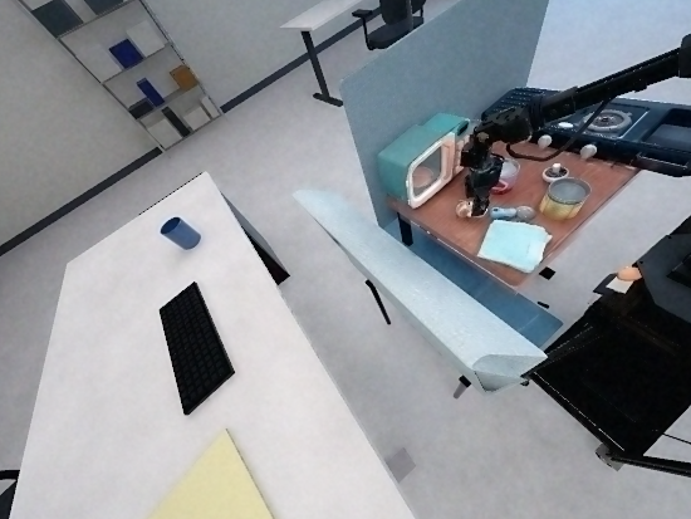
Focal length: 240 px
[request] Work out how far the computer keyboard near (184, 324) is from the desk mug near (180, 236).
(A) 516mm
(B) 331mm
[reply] (B) 331mm
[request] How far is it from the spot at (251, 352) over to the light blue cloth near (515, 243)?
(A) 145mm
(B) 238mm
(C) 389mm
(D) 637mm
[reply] (D) 637mm
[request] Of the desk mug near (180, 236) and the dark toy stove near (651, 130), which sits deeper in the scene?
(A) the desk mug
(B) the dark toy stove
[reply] (A) the desk mug
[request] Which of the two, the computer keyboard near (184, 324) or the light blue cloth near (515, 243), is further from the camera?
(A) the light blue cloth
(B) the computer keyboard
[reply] (B) the computer keyboard
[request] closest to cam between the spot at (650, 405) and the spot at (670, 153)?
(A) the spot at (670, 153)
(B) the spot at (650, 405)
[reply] (A) the spot at (670, 153)
